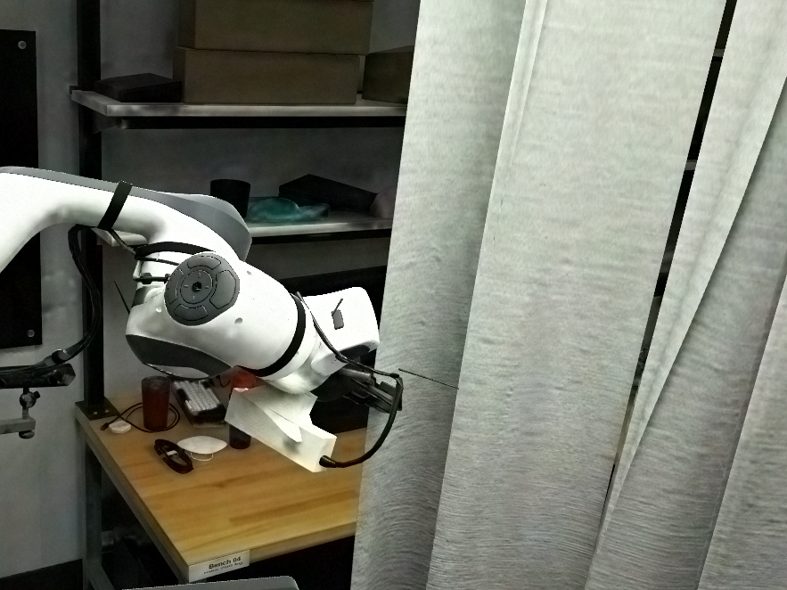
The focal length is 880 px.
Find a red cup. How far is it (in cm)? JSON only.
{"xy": [155, 391], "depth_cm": 256.8}
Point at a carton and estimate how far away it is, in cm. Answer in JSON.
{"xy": [318, 31], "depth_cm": 240.1}
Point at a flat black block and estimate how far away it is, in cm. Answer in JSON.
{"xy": [146, 84], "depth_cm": 225.8}
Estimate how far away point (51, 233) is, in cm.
257.7
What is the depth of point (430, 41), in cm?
90.7
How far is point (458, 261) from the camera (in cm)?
102.6
